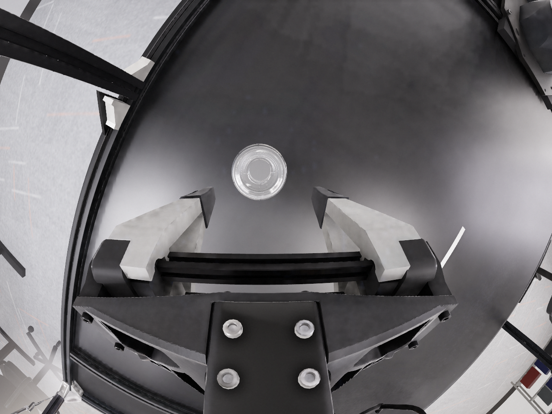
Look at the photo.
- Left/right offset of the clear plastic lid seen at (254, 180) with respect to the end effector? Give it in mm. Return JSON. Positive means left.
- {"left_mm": 8}
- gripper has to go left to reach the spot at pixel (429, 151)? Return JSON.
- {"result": false}
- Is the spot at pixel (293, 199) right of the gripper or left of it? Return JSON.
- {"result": "right"}
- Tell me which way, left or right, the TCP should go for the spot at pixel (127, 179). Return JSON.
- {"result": "left"}
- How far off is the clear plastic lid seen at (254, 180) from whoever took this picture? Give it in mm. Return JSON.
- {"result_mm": 202}
